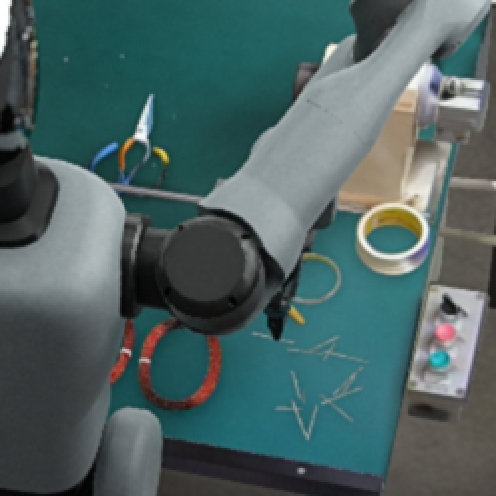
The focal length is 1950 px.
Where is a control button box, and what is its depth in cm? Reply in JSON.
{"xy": [429, 399], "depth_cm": 245.3}
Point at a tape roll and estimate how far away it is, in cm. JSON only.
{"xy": [405, 216], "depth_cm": 260.9}
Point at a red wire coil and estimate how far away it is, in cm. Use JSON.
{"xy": [208, 383], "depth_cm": 249.5}
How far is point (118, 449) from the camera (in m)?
2.17
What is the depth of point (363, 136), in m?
1.88
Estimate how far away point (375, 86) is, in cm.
187.4
